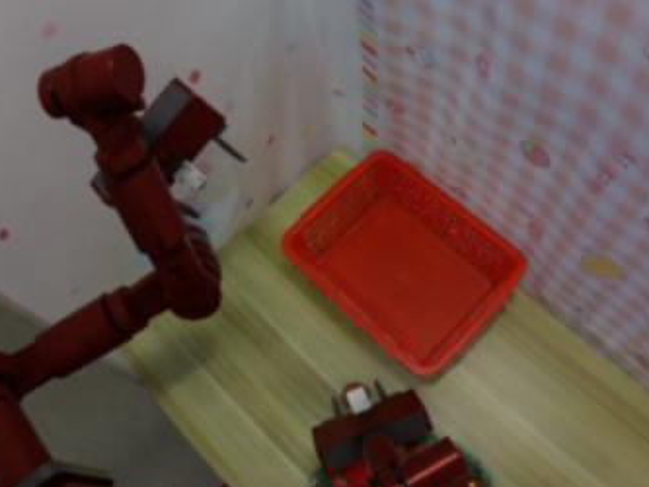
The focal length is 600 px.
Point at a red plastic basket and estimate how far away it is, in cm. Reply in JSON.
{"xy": [379, 289], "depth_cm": 105.9}
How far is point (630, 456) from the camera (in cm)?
83.9
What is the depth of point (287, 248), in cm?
100.9
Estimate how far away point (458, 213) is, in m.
1.011
